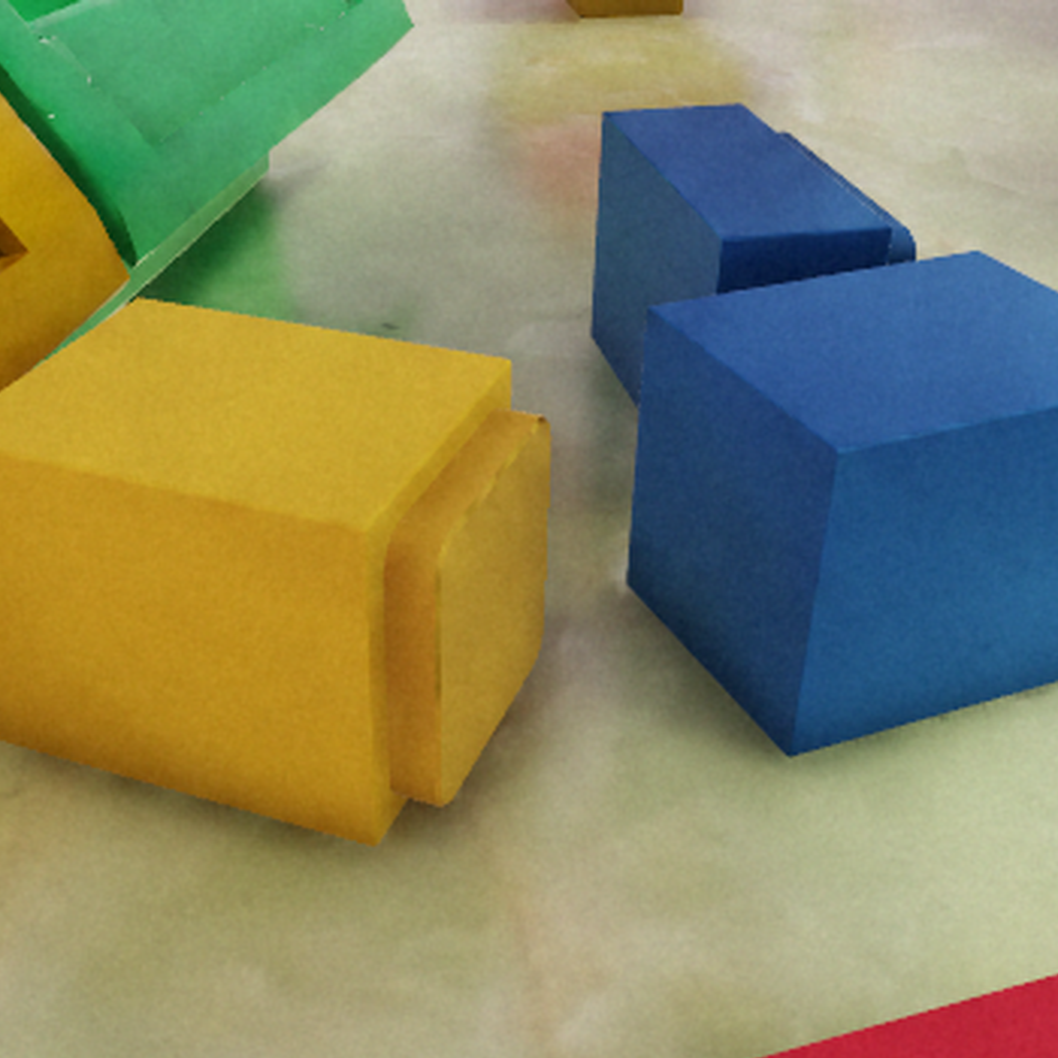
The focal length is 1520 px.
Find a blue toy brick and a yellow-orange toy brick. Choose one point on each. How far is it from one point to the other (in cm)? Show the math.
Blue toy brick: at (920, 572), depth: about 13.1 cm
Yellow-orange toy brick: at (204, 645), depth: about 12.3 cm
Difference across the image: about 6.1 cm
Depth difference = 13.1 - 12.3 = 0.8 cm
Total distance = sqrt(difference across the image^2 + depth difference^2) = sqrt(6.1^2 + 0.8^2) = 6.2 cm
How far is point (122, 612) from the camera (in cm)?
12.5
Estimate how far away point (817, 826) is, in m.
0.131
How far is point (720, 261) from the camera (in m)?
0.161
